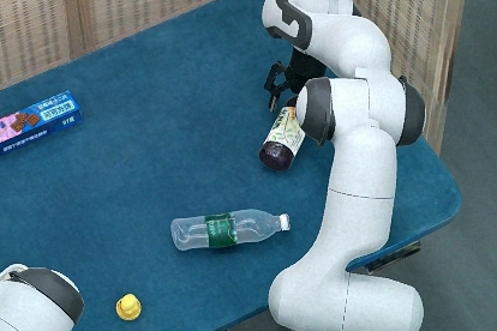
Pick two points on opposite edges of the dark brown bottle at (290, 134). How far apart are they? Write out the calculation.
Actual size ≈ 6.7 cm
Endpoints: (272, 125), (302, 140)
Size in the image = √((302 - 272)² + (140 - 125)²) = 34 px
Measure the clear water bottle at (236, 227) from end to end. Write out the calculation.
Actual size ≈ 21.4 cm
Endpoints: (172, 236), (282, 222)
Size in the image = √((282 - 172)² + (236 - 222)²) = 111 px
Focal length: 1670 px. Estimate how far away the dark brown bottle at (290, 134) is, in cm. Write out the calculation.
Distance from the camera = focal length · actual size / size in the image = 1670 · 6.7 / 34 = 329.1 cm
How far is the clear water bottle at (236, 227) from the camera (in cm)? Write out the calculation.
Distance from the camera = focal length · actual size / size in the image = 1670 · 21.4 / 111 = 322.0 cm
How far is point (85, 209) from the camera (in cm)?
331.0
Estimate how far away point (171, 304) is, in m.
3.19
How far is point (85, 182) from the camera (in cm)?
334.6
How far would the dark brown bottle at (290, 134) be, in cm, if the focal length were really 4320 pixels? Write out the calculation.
Distance from the camera = focal length · actual size / size in the image = 4320 · 6.7 / 34 = 851.3 cm
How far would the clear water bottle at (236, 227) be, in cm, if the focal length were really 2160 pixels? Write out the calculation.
Distance from the camera = focal length · actual size / size in the image = 2160 · 21.4 / 111 = 416.4 cm
